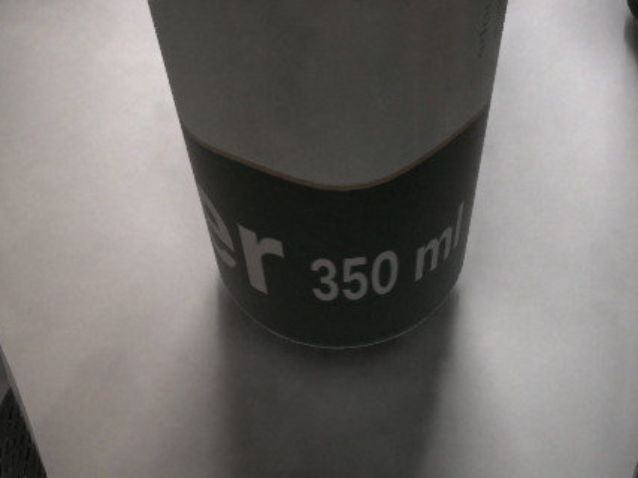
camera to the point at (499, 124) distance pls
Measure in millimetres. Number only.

214

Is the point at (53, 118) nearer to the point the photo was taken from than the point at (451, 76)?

No.

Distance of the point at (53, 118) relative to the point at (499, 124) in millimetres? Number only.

123

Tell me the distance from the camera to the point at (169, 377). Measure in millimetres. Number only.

174

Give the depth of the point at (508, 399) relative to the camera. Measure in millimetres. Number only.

168

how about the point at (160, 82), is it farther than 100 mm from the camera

Yes.

